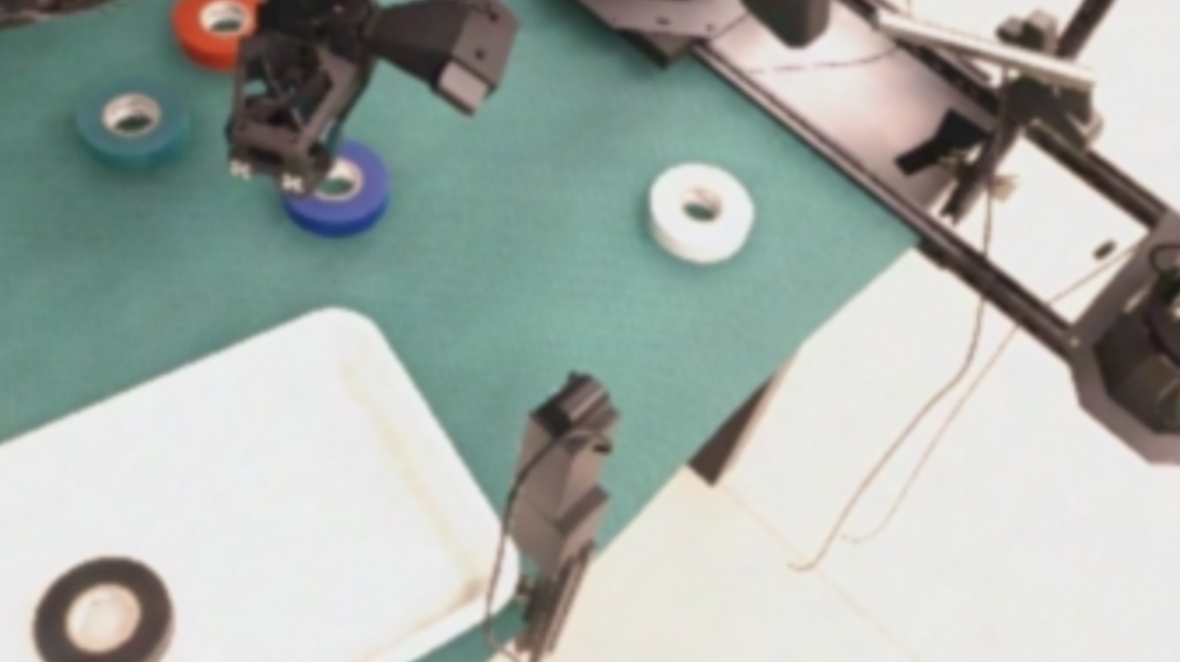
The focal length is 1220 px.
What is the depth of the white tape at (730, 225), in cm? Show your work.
True span: about 7.3 cm
Edges: (651, 197), (745, 228)
Apparent span = sqrt((745 - 651)^2 + (228 - 197)^2) = 99 px
Depth = focal length * true span / apparent span = 1220 * 7.3 / 99 = 90.0 cm
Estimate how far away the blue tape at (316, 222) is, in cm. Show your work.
True span: about 7.4 cm
Edges: (302, 227), (384, 163)
Apparent span = sqrt((384 - 302)^2 + (227 - 163)^2) = 104 px
Depth = focal length * true span / apparent span = 1220 * 7.4 / 104 = 86.8 cm
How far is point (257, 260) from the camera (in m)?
0.833
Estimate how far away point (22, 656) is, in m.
0.667
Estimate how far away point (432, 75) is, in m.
0.674
